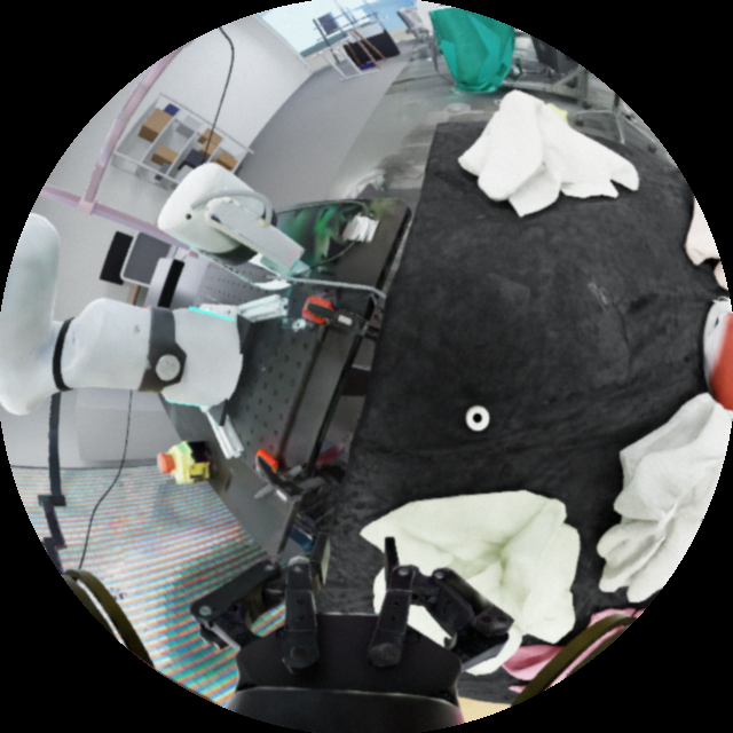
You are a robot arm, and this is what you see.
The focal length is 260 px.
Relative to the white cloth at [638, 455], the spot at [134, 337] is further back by 9 centimeters.
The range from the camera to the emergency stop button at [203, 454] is 40 centimeters.
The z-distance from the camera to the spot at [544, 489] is 16 centimeters.
